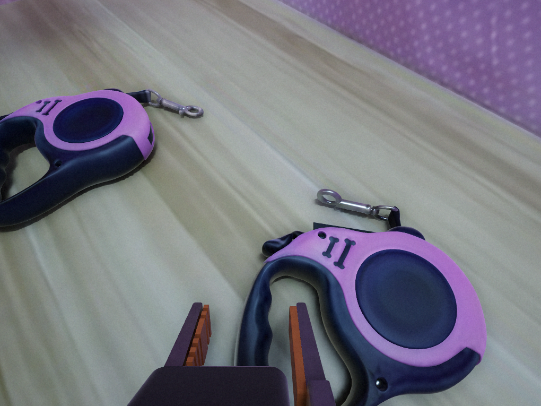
depth from camera for the pink retractable leash near [417, 313]
I need it in mm.
137
what depth is pixel [67, 230] at
I need it in mm.
194
Pixel [348, 223] further away than pixel [329, 279]? True or false?
True
How far off is the pink retractable leash near [417, 313] from pixel [427, 182] (mm)?
117
From where this photo was taken, how far away is pixel [427, 182] (mm)?
218
What distance is pixel [60, 33] from the camera at (mm)?
332
